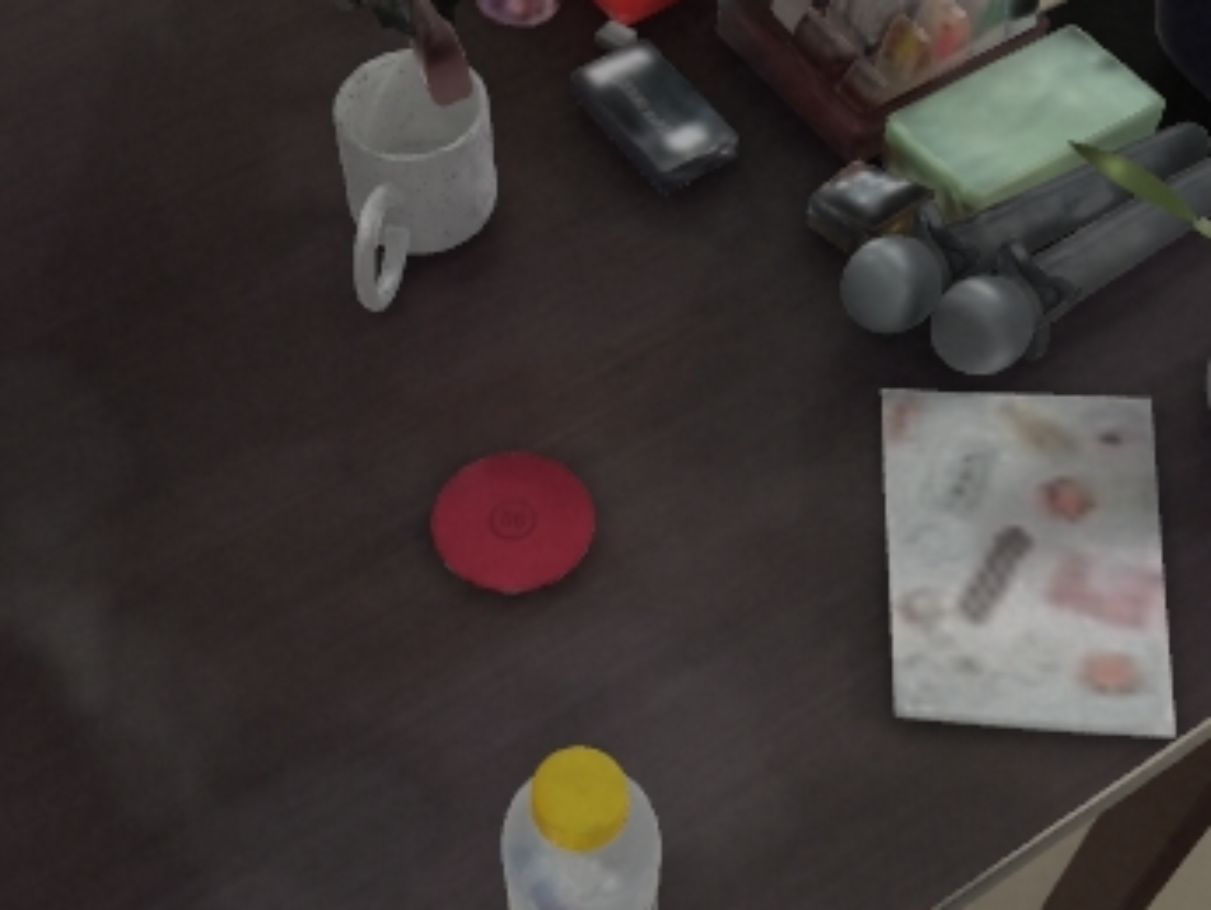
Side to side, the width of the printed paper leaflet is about 14 cm.
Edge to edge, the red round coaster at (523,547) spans 9 cm.
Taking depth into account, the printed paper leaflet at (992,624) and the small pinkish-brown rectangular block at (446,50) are 43 cm apart.
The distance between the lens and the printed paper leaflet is 91 cm.
